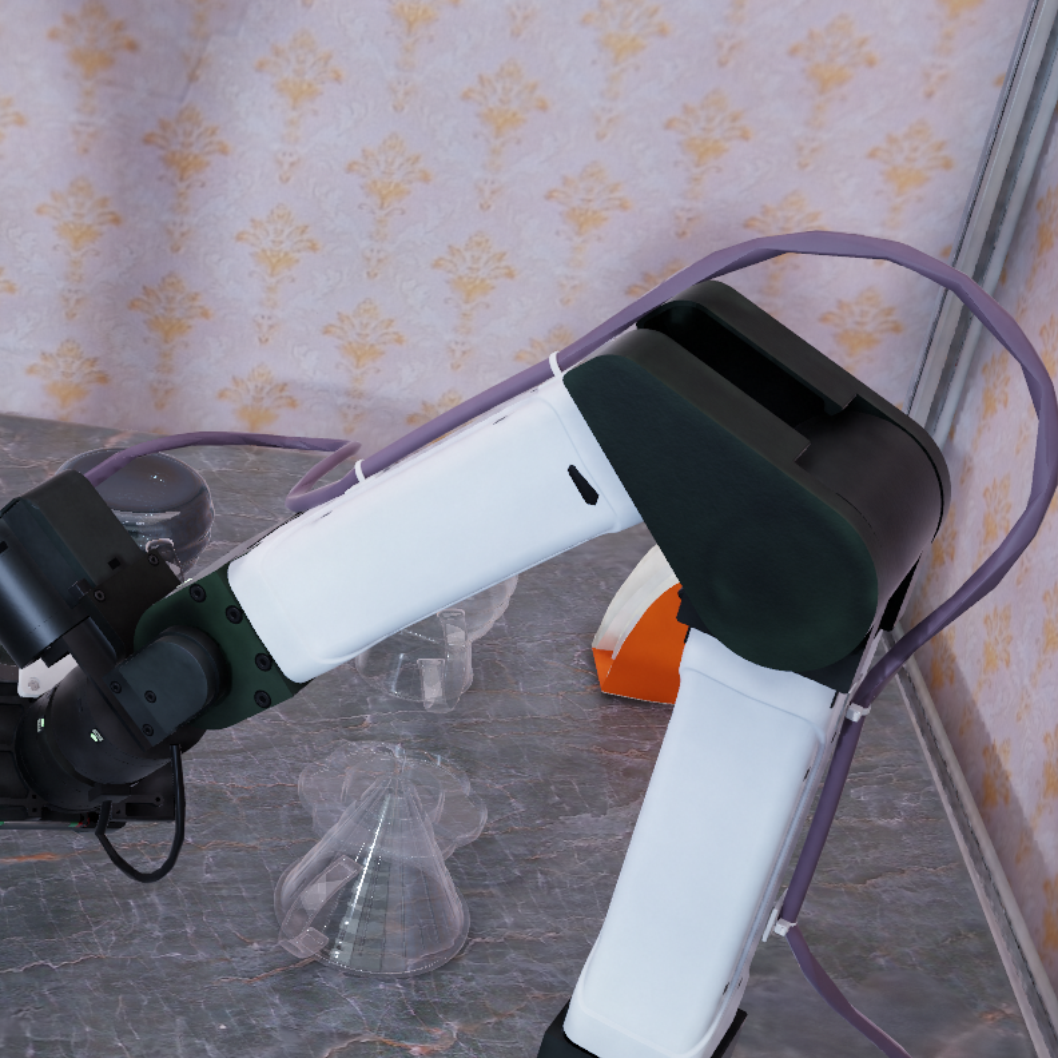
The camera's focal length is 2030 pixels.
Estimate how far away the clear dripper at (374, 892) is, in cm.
108.6
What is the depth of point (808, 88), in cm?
139.2
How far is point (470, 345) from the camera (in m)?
1.495
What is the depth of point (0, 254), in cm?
145.8
